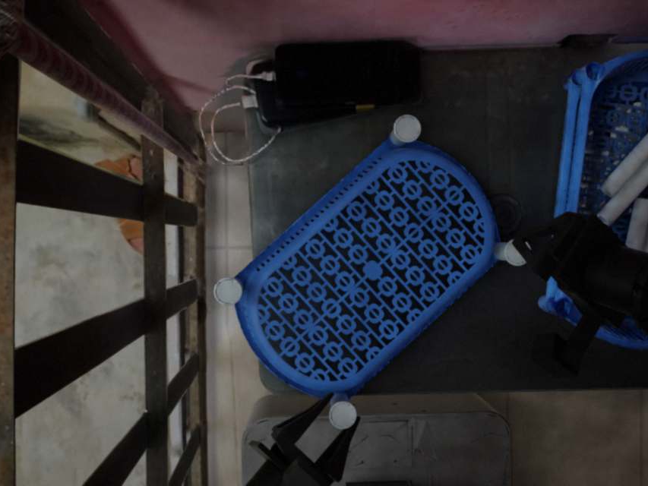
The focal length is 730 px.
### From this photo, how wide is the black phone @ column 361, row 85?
About 3.2 inches.

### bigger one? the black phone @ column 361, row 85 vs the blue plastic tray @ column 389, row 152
The blue plastic tray.

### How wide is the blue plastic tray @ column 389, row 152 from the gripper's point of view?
About 7.9 inches.

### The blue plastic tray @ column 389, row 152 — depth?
About 34.2 inches.

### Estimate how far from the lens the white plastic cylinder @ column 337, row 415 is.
About 31.9 inches.

